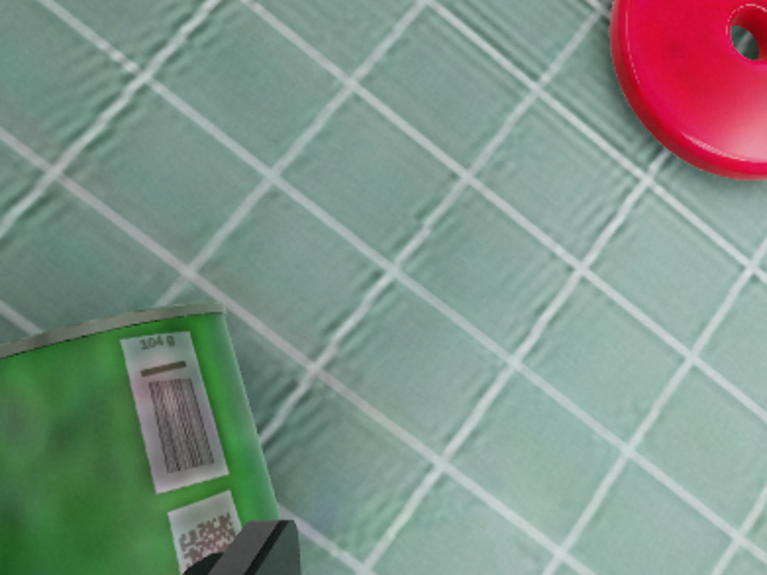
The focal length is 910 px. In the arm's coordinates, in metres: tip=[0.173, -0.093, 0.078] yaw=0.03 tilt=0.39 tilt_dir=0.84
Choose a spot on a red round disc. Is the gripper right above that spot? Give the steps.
Red round disc: pixel (689, 53)
Spot straight below the gripper: (433, 485)
Gap right in the picture ~ 0.084 m
Gap up in the picture ~ 0.138 m
Picture right, in the arm's axes = (cos(yaw), sin(yaw)) = (cos(0.03), sin(0.03)) = (1.000, 0.030)
Picture up, in the arm's axes = (-sin(yaw), cos(yaw)) = (-0.030, 1.000)
Move = gap right * picture right + gap up * picture up = 0.084 * (1.000, 0.030) + 0.138 * (-0.030, 1.000) = (0.080, 0.141) m
Goal = tip + move = (0.173, -0.093) + (0.080, 0.141) = (0.253, 0.048) m
Distance to move = sqrt(0.080**2 + 0.141**2) = 0.162 m
Lined up (within 0.02 m)? 0.162 >= 0.02, so no
